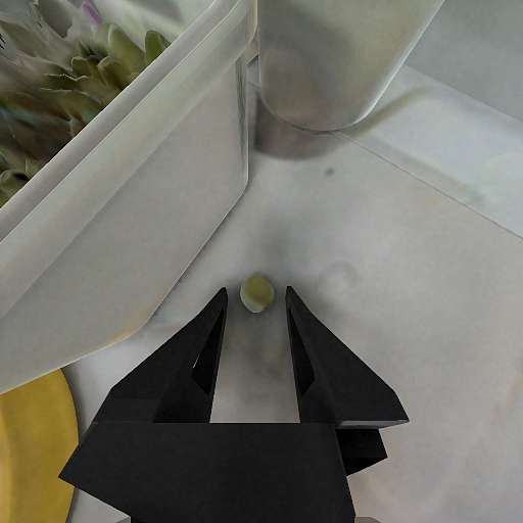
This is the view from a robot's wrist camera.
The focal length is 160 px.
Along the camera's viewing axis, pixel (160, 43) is 90 mm out.
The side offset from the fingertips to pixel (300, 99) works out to 39 mm right.
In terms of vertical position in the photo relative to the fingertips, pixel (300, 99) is further up.
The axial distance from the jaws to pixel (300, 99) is 121 mm.
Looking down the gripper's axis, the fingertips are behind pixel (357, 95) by 113 mm.
